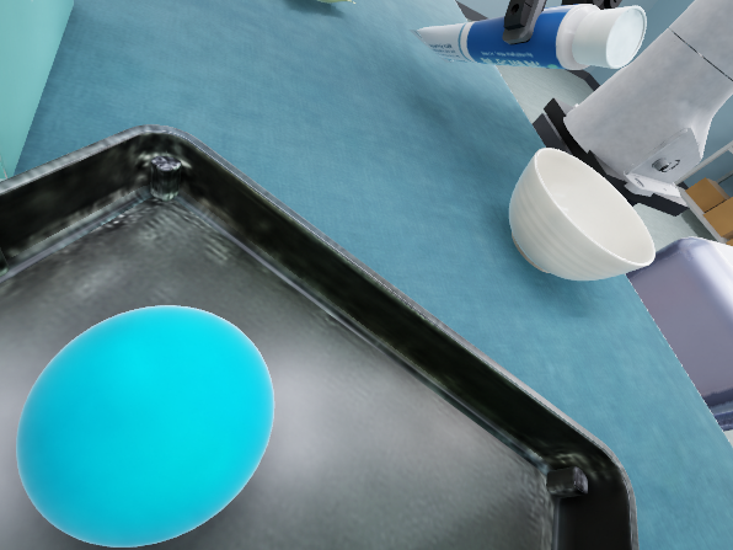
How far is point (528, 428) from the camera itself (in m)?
0.19

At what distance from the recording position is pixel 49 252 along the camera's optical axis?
6.01 inches

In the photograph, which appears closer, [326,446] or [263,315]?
[326,446]

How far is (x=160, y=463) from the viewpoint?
0.08 meters

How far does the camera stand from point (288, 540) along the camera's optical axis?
0.443ft

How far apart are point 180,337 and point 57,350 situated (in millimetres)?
76

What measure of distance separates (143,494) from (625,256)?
351 millimetres

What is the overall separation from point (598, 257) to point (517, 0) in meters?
0.18

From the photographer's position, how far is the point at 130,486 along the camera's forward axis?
0.08 m

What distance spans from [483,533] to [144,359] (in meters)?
0.16

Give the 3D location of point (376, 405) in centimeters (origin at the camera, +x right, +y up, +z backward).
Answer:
(0.5, -6.3, -18.0)

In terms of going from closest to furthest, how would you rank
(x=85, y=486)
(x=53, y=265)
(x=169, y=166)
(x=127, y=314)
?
1. (x=85, y=486)
2. (x=127, y=314)
3. (x=53, y=265)
4. (x=169, y=166)

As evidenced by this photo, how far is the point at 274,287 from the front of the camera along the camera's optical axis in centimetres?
19.1

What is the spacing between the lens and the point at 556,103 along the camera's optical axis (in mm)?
566

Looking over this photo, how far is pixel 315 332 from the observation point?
0.19 m

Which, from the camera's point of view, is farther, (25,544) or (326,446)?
(326,446)

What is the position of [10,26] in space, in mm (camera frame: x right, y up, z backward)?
(-144, 100, -150)
